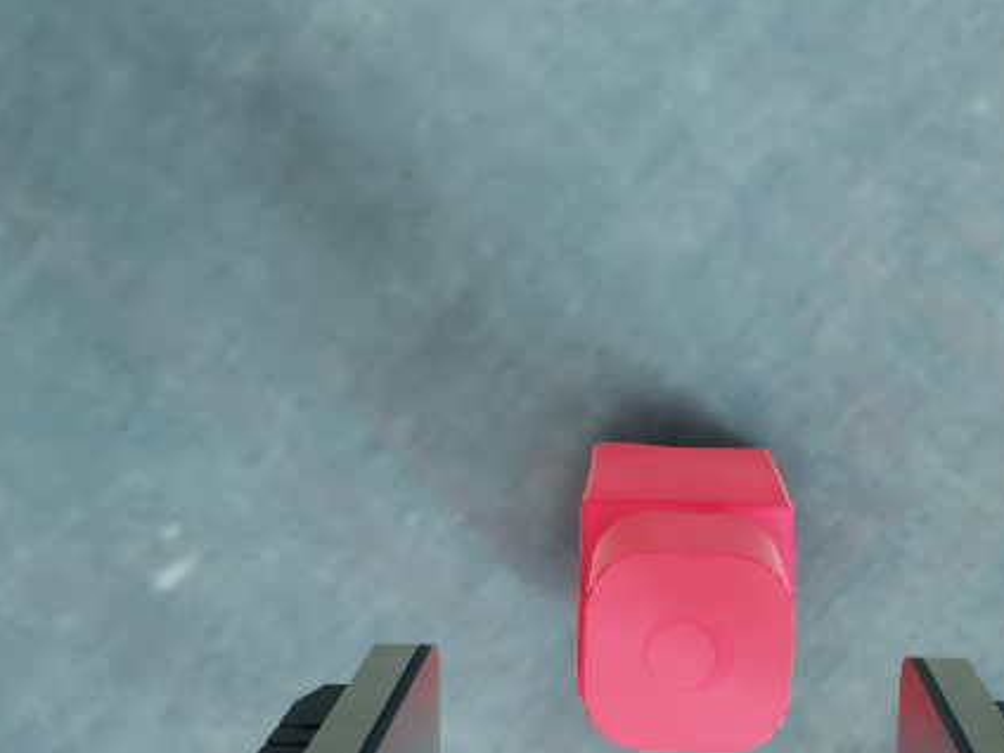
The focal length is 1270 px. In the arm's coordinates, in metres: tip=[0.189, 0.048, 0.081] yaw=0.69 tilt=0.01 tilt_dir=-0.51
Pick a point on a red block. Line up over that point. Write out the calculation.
Red block: pixel (676, 616)
Where the gripper would land: (668, 651)
Error right in the picture ≈ 0.000 m
Error up in the picture ≈ 0.005 m
Picture right, in the arm's axes = (cos(yaw), sin(yaw)) = (cos(0.69), sin(0.69)) = (0.771, 0.637)
Picture up, in the arm's axes = (-sin(yaw), cos(yaw)) = (-0.637, 0.771)
Move = error right × picture right + error up × picture up = 0.000 × (0.771, 0.637) + 0.005 × (-0.637, 0.771) = (-0.003, 0.004) m
New position = tip + move = (0.189, 0.048) + (-0.003, 0.004) = (0.186, 0.052) m
Length of the move = √((-0.003)² + 0.004²) = 0.005 m
Lined up already (within 0.02 m)? 0.005 < 0.02, so yes
